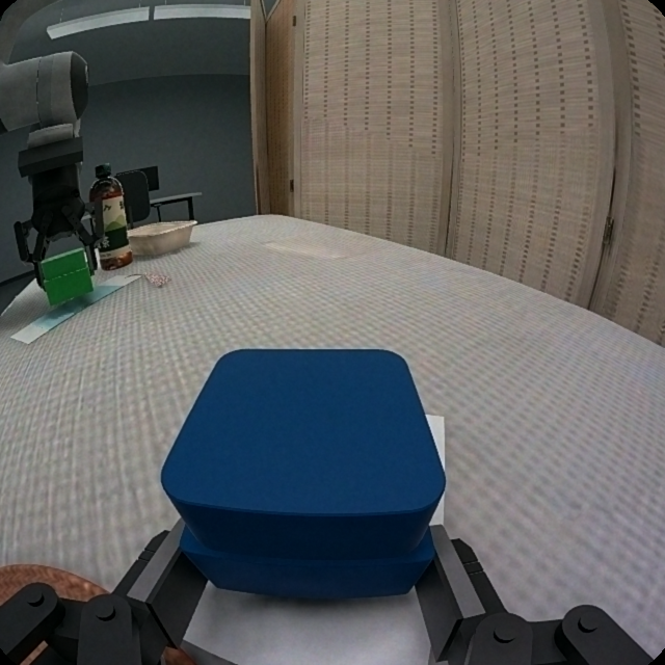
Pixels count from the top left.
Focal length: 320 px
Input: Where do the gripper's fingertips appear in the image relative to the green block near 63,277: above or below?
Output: Below
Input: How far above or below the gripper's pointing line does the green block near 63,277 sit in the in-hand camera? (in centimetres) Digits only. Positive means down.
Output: -11.4
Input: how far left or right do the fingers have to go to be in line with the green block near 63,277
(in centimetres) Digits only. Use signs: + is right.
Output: -31.8
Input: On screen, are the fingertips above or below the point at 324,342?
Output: Below
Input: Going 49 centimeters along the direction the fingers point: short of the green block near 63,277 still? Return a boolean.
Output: False
